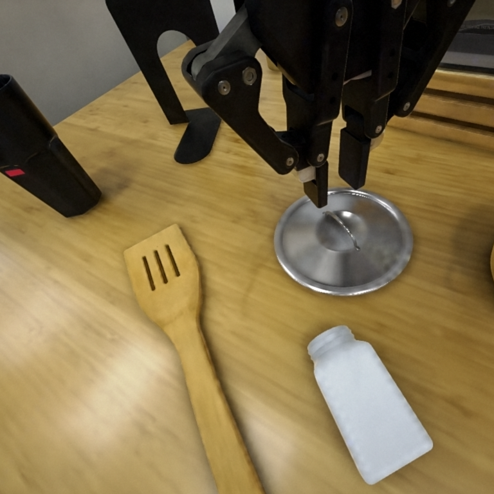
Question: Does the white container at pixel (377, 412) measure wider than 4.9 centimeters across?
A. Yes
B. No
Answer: B.

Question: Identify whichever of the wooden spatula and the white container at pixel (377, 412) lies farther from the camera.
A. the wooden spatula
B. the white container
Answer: A.

